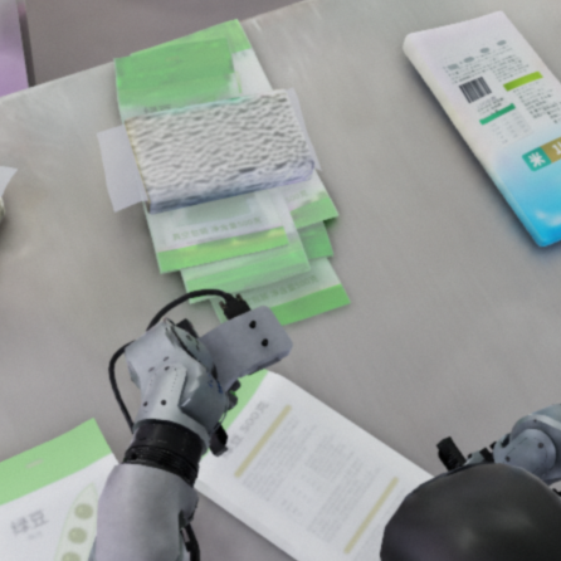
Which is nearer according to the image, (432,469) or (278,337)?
(278,337)

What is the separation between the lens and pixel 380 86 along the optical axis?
139.4 centimetres

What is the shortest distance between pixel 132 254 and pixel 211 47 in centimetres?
26.8

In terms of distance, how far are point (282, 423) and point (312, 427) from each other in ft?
0.10

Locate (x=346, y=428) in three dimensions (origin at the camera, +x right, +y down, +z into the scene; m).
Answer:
(0.063, 0.140, 1.145)

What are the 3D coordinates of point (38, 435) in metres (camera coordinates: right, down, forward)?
(-0.232, 0.149, 1.146)

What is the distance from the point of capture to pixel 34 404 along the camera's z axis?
116.1 cm

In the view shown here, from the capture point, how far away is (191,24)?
242.3cm

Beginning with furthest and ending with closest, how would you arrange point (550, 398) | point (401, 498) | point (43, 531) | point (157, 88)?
point (157, 88) > point (550, 398) > point (401, 498) > point (43, 531)

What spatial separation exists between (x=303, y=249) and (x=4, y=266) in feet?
1.01

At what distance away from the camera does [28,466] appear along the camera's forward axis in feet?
3.53

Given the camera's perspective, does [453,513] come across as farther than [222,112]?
No

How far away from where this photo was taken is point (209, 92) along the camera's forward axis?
1.34 metres

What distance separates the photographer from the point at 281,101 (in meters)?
1.31

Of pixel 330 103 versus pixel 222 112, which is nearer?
pixel 222 112

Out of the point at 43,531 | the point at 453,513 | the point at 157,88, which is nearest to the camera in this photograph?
the point at 453,513

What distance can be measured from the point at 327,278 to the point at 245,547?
0.988 ft

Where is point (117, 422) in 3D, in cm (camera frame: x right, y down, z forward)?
(-15.8, 13.7, 116.0)

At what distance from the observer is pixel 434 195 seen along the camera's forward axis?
1.33 m

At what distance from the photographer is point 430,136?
1365 mm

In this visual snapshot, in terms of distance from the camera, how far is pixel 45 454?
1.08 metres

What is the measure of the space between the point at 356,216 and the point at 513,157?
0.19m

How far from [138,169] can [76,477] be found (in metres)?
0.35
